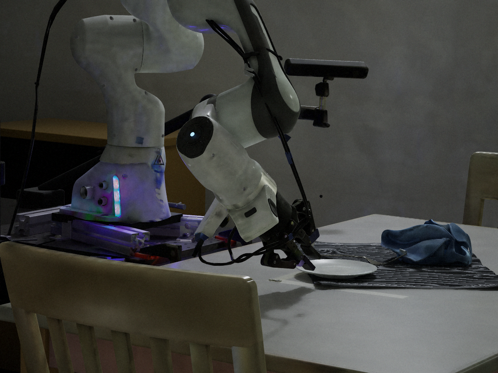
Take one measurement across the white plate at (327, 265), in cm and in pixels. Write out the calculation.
Real size ≈ 13.7 cm
Opposite edges: (297, 268), (377, 268)
Size in the image = 377 − 297 = 80 px
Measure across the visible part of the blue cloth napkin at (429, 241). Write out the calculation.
Real size ≈ 16.5 cm
Opposite edges: (381, 239), (471, 243)
Size in the image = √((471 − 381)² + (243 − 239)²) = 90 px
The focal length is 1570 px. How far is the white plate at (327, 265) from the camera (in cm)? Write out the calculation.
Distance from the camera = focal length × real size / size in the image = 1570 × 13.7 / 80 = 268.9 cm
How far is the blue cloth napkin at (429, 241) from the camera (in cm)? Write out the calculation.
Distance from the camera = focal length × real size / size in the image = 1570 × 16.5 / 90 = 287.8 cm
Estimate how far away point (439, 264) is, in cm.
280.0
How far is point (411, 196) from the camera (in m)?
4.30
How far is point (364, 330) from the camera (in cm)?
230.3
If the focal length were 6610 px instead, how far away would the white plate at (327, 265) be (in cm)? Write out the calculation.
Distance from the camera = focal length × real size / size in the image = 6610 × 13.7 / 80 = 1132.0 cm
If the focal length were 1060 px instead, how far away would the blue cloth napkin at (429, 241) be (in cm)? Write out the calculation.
Distance from the camera = focal length × real size / size in the image = 1060 × 16.5 / 90 = 194.3 cm
